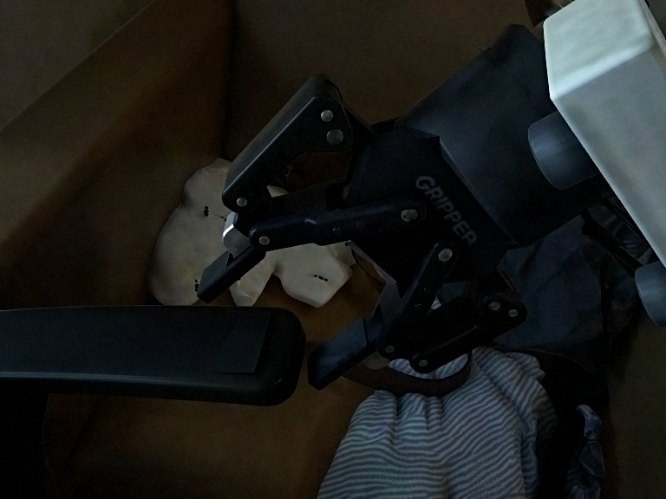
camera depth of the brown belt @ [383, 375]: 59.9 cm.
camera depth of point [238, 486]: 57.9 cm.
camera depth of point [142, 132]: 58.2 cm.
